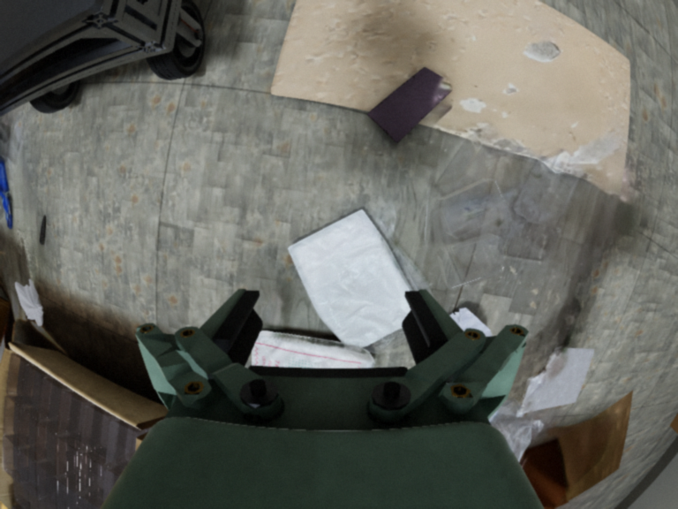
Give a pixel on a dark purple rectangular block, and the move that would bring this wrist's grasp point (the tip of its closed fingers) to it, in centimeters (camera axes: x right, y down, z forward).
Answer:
[407,102], offset (11.8, -28.0, 28.3)

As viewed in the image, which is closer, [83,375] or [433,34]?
[433,34]

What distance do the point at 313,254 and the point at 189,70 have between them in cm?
39.3

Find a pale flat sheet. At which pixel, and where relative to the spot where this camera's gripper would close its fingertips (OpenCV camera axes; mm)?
(551, 390), offset (580, 343, 455)

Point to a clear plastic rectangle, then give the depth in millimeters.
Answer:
[466,261], 508 millimeters

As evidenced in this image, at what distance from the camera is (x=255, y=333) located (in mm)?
147

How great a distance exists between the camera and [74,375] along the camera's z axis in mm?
489

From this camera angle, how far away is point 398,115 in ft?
1.519

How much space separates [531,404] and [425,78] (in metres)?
0.817

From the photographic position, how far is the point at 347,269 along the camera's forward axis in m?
0.531

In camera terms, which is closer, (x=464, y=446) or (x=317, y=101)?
(x=464, y=446)

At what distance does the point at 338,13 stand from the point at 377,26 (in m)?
0.073

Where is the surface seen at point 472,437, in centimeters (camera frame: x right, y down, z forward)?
(2.9, 3.9, 5.3)

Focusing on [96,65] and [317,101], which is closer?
[96,65]

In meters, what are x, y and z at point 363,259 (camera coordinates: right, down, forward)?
(0.042, 0.008, 0.527)

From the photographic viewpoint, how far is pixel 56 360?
0.510m

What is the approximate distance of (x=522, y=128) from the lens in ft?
1.535

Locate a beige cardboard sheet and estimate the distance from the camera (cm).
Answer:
[581,96], 43.8 cm

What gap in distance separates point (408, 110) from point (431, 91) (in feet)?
0.184

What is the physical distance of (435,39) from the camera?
0.429m

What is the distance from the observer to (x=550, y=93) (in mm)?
443
